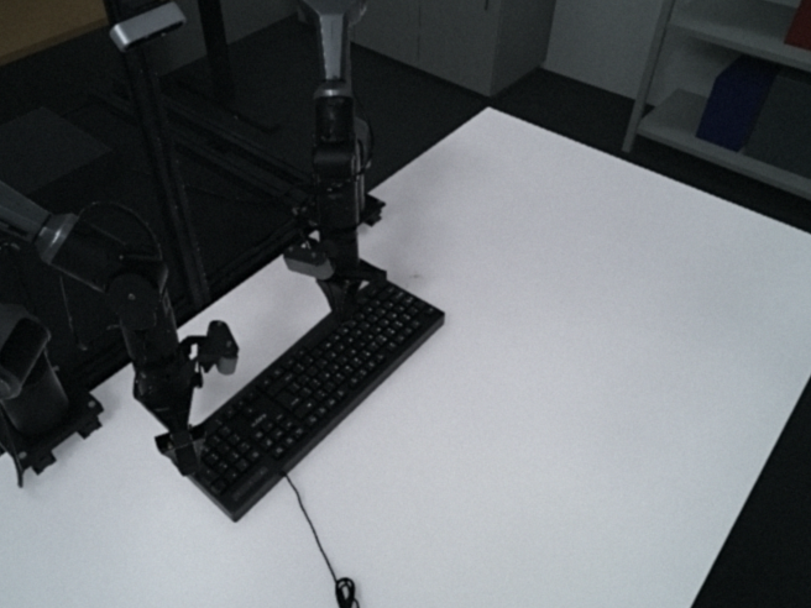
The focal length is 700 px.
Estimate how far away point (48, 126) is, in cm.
144.4
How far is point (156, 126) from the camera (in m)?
0.924
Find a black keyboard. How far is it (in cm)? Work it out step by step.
Pixel: (294, 380)
Edge pixels: (200, 490), (408, 291)
Size in the image = sqrt((408 - 200)**2 + (490 - 291)**2) = 288 px
Real size ~ 43.5 cm
Distance = focal length * real size / size in the image = 700 * 43.5 / 288 = 105.7 cm
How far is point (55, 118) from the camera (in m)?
1.469
